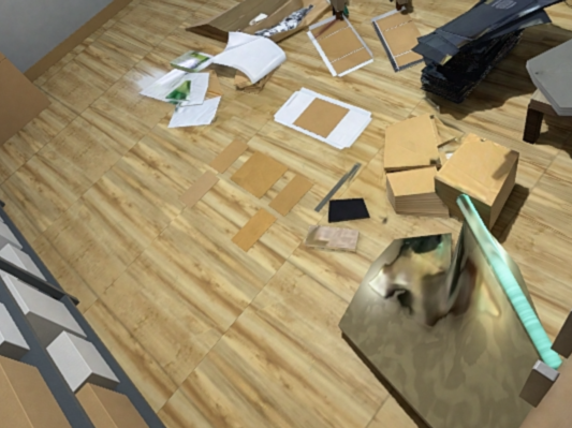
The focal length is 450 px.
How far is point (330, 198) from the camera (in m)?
1.85
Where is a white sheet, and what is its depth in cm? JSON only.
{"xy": [340, 116], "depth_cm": 207.6}
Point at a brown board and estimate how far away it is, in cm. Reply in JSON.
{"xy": [249, 237], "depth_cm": 185.8}
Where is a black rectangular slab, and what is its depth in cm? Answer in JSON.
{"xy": [339, 212], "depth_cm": 177.8}
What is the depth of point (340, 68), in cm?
225.6
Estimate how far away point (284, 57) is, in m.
2.41
